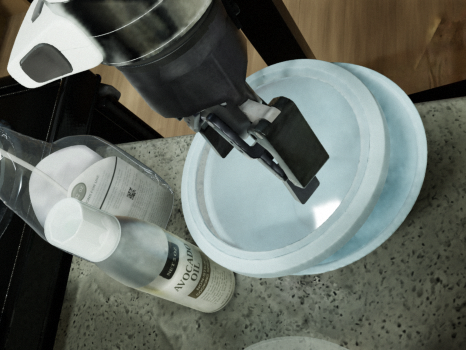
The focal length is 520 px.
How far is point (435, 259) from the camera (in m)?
0.417
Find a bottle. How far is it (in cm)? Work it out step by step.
Location: (79, 220)
Edges: (47, 214), (117, 244)
Span in the image = √((117 − 47)² + (244 − 214)²) = 76 px
Actual span ≈ 5.1 cm
Depth = focal length × actual span / span in the image = 520 × 5.1 / 76 = 34.9 cm
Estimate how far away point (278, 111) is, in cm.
30.1
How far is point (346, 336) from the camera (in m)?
0.429
